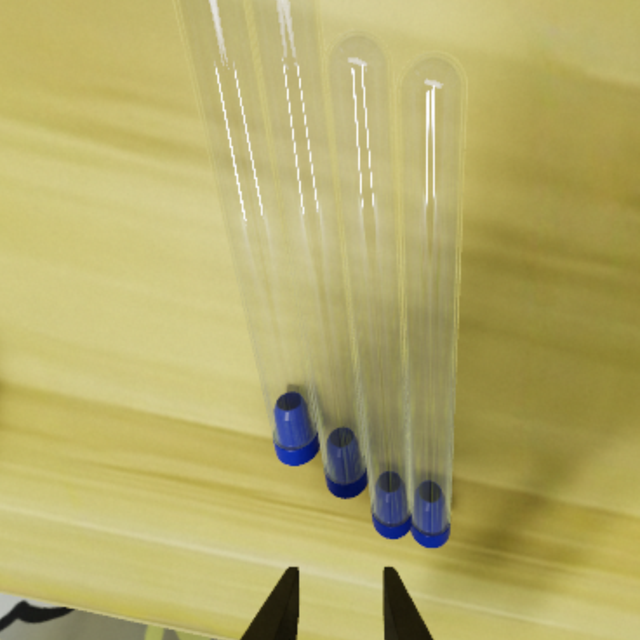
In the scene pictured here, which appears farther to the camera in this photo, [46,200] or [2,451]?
[2,451]

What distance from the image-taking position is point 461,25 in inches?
2.82

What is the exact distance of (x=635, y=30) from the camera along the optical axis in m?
0.07

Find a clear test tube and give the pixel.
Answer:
[432,98]

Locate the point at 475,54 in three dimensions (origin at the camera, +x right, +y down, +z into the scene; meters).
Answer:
(0.036, -0.062, 0.074)

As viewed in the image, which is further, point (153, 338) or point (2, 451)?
point (2, 451)

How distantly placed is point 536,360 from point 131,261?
0.13 meters

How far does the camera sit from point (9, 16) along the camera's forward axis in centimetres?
8.8

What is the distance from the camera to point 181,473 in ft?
0.59

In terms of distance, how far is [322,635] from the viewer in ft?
0.80

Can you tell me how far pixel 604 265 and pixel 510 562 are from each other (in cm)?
14.7

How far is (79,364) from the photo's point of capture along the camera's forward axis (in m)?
0.15

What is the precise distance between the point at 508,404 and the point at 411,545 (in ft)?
0.30

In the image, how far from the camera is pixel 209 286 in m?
0.12

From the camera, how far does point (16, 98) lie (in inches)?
3.90

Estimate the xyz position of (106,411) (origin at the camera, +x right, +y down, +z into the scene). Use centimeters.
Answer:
(-8.1, 3.1, 16.4)

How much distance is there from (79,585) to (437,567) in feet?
0.66
